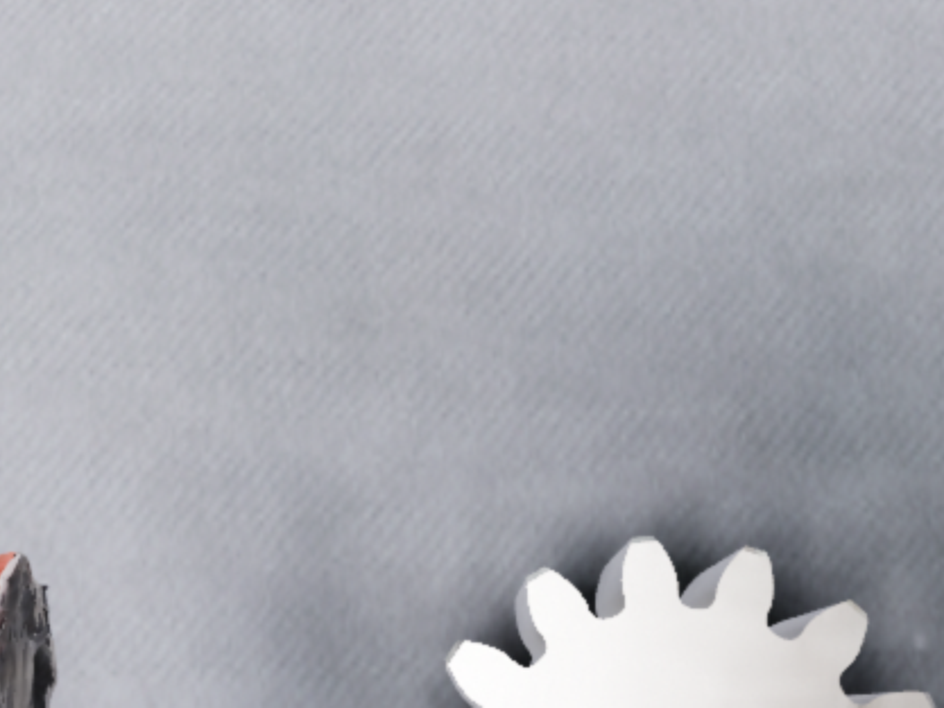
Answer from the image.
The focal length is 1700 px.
Shift needed to aim at the surface at <689, 681>, excluding any forward motion?
Right 1.0 cm; down 1.8 cm.
For alignment with the surface at <809, 525>, what lateral step should the arm take?
Options: left 2.5 cm | right 2.5 cm
right 2.5 cm
By how much should the gripper move forward to bring its tips level with the surface at <582, 573>?
Options: 1.3 cm | 2.5 cm | 0.7 cm | 4.7 cm
4.7 cm
How far must the end effector move forward until its tips are level with the surface at <809, 525>?
Options: 3.0 cm | 5.0 cm | 1.8 cm | 8.4 cm
5.0 cm
Please estimate how far the surface at <689, 681> lies ahead of the gripper tips along its pointing axis.
Options: 2.1 cm | 4.3 cm
2.1 cm
how far is the surface at <582, 573> off the gripper centerline, left or right?
Right 0.4 cm.
